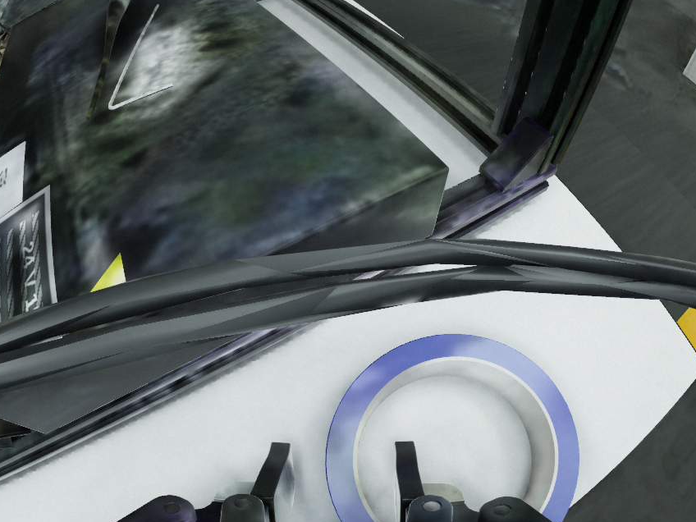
The point at (529, 446) lies at roughly 15.8 cm from the camera.
The distance between the lens and the blue tape roll @ (346, 426) is 14.4 cm.
In camera coordinates, the point at (222, 203) has a depth of 13.5 cm.
A straight line from the point at (150, 420) to the point at (222, 203) would be 11.1 cm long.
The 3D distance between the blue tape roll @ (346, 426) and the point at (400, 317) comes to 6.5 cm.
